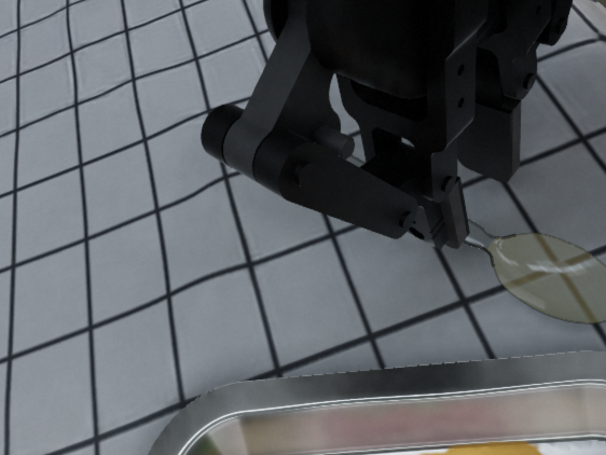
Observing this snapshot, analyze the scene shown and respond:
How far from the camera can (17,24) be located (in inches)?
14.01

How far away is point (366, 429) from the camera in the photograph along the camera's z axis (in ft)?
0.570

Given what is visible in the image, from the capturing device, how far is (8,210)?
0.274 metres

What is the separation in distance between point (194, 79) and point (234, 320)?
0.487 feet

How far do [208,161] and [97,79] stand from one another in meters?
0.110

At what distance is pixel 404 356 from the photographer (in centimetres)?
19.2

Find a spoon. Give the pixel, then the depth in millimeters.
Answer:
(578,281), 186 millimeters

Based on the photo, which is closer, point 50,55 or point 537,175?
point 537,175

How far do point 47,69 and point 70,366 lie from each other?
0.199 m

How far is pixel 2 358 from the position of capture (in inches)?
9.12

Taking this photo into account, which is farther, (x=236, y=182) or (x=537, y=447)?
(x=236, y=182)

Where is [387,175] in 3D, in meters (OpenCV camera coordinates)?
(0.023, -0.014, 0.139)

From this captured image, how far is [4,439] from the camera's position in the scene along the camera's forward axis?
0.699 ft

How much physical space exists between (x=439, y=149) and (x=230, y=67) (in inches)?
7.60

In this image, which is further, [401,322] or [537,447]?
[401,322]

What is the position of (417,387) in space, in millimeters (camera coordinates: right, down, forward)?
(38, 53, 169)

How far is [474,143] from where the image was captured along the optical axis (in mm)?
181

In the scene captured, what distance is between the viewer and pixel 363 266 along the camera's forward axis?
0.212 m
